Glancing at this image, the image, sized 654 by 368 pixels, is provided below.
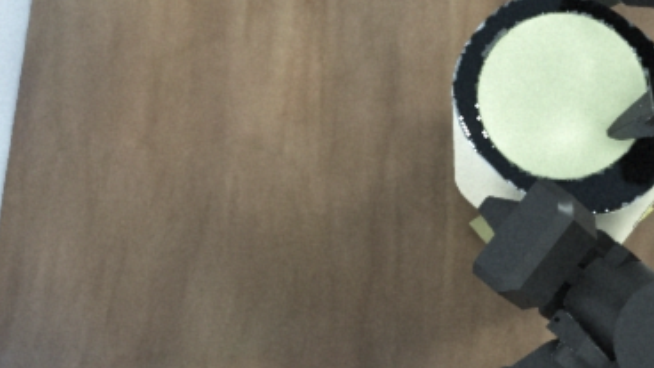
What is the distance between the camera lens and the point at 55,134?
3.484ft

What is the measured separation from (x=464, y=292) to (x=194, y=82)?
10.69 inches

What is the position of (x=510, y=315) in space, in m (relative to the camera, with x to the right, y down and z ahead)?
(0.131, 0.094, 0.946)

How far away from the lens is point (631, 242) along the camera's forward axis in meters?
0.942

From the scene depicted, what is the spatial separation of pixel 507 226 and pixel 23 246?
1.616 ft

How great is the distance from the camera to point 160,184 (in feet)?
3.384

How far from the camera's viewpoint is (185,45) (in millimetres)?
1061

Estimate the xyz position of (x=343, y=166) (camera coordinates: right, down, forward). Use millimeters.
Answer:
(13, -13, 1004)

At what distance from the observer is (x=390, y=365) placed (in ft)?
3.131

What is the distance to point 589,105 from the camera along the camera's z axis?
75.8 centimetres

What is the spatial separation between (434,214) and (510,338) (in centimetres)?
10.8

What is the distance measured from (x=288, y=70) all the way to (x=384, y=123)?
0.089 m

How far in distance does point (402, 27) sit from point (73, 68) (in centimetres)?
26.4

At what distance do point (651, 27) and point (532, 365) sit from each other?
37.3 centimetres

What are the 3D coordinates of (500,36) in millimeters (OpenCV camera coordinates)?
(101, -86, 770)

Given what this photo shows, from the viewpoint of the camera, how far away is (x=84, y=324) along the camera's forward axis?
1012 mm

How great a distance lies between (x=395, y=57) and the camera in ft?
3.348

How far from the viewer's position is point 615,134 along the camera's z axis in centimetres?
73.9
